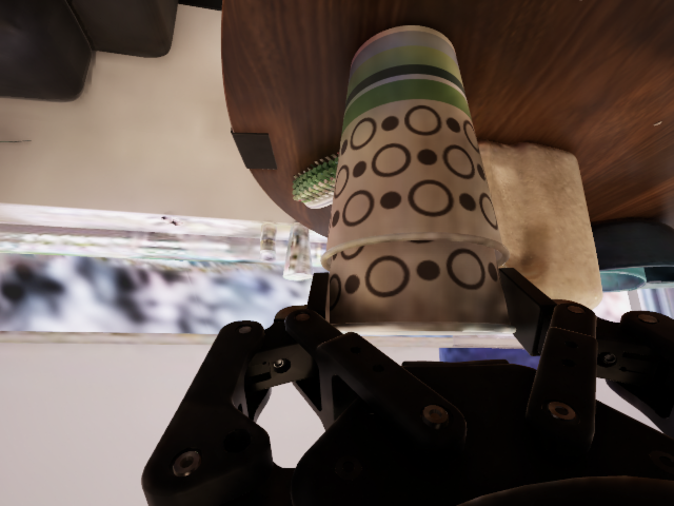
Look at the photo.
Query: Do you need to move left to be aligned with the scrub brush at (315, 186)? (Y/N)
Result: Y
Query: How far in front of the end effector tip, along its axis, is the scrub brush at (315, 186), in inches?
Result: 5.2 in from the fingertips.
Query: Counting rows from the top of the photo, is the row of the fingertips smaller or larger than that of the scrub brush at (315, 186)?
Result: The row number is larger for the fingertips.
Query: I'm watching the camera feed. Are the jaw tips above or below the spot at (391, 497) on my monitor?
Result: The jaw tips appear above the spot at (391, 497) in the image.
